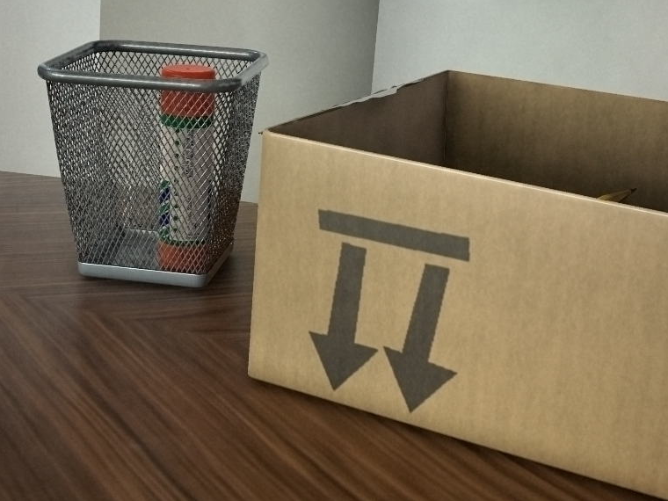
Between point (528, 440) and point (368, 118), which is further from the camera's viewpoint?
point (368, 118)

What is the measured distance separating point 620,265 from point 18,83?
6.802ft

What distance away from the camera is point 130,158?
2312 mm

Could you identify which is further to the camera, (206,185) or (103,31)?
(103,31)

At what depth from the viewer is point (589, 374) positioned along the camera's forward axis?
0.455 meters

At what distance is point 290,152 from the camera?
496mm

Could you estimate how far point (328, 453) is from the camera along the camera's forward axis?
475 millimetres

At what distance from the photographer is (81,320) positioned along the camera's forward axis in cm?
59.3

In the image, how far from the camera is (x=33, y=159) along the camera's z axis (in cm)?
237.5

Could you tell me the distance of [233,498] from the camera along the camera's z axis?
1.440ft

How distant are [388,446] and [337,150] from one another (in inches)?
4.49

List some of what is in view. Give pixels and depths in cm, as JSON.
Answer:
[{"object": "grey mesh pen holder", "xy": [120, 260], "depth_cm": 64.2}]

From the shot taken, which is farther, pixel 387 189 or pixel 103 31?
pixel 103 31

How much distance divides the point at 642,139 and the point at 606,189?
0.032 metres

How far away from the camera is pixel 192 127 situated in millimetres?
604

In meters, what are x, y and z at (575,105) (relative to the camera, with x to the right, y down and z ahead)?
(0.121, -0.073, 0.636)

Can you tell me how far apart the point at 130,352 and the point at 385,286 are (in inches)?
5.25

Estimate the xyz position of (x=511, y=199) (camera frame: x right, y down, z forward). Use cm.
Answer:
(6.3, -1.8, 45.2)
